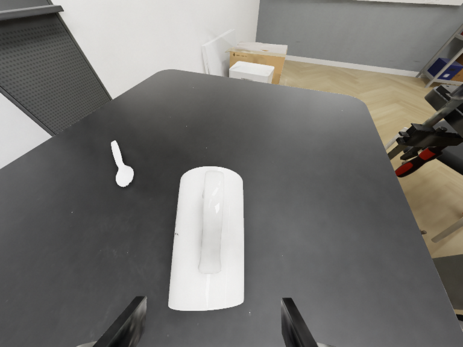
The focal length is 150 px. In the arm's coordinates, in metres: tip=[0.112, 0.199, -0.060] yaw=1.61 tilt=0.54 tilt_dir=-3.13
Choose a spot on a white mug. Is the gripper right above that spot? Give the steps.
White mug: pixel (208, 279)
Going straight down, the gripper lands at: (216, 298)
Gap right in the image ≈ -0.008 m
Gap up in the image ≈ 0.012 m
Image right, in the arm's axes = (cos(yaw), sin(yaw)) = (cos(1.61), sin(1.61)) = (-0.039, 0.999)
Image up, in the arm's axes = (-sin(yaw), cos(yaw)) = (-0.999, -0.039)
Move = gap right × image right + gap up × image up = -0.008 × (-0.039, 0.999) + 0.012 × (-0.999, -0.039) = (-0.012, -0.008) m
Target = tip + move = (0.112, 0.199) + (-0.012, -0.008) = (0.100, 0.191) m
Distance to move = √((-0.012)² + (-0.008)²) = 0.014 m
Lined up (within 0.02 m)? 0.014 < 0.02, so yes
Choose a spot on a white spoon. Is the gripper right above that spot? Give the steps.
White spoon: pixel (123, 178)
Going straight down, the gripper lands at: (216, 298)
Gap right in the image ≈ -0.176 m
Gap up in the image ≈ 0.160 m
Image right, in the arm's axes = (cos(yaw), sin(yaw)) = (cos(1.61), sin(1.61)) = (-0.039, 0.999)
Image up, in the arm's axes = (-sin(yaw), cos(yaw)) = (-0.999, -0.039)
Move = gap right × image right + gap up × image up = -0.176 × (-0.039, 0.999) + 0.160 × (-0.999, -0.039) = (-0.153, -0.182) m
Target = tip + move = (0.112, 0.199) + (-0.153, -0.182) = (-0.041, 0.017) m
Distance to move = √((-0.153)² + (-0.182)²) = 0.238 m
Lined up (within 0.02 m)? 0.238 ≥ 0.02, so no
